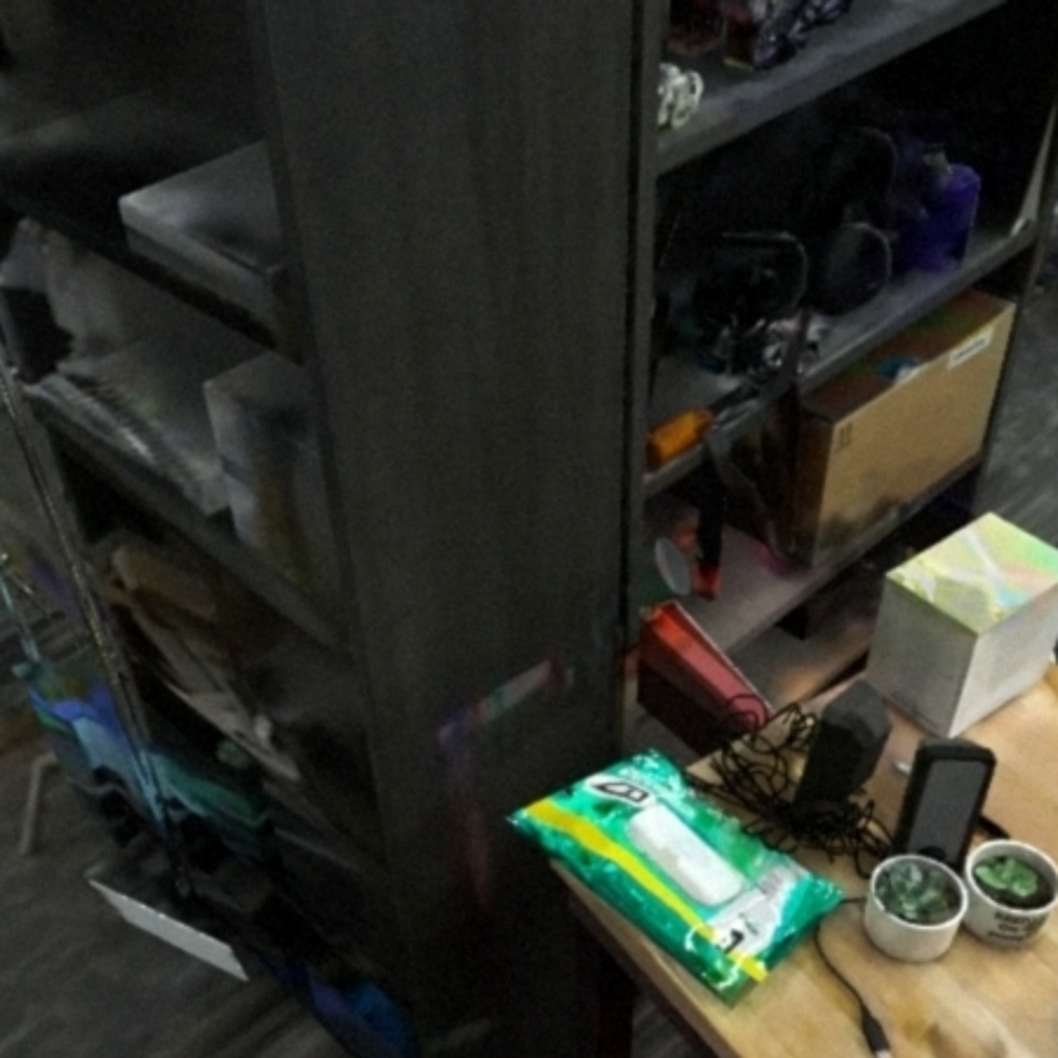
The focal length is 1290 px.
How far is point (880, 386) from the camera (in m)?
1.804
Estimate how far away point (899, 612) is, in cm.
130.5
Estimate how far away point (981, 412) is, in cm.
204.5
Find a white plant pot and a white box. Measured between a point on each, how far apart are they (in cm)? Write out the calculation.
White plant pot: at (906, 894), depth ≈ 113.9 cm
White box: at (976, 654), depth ≈ 125.1 cm
Offset across the image ≈ 24.1 cm
Depth offset = 125.1 - 113.9 = 11.2 cm
Straight-line distance = sqrt(offset across the image^2 + depth offset^2) = sqrt(24.1^2 + 11.2^2) = 26.6 cm
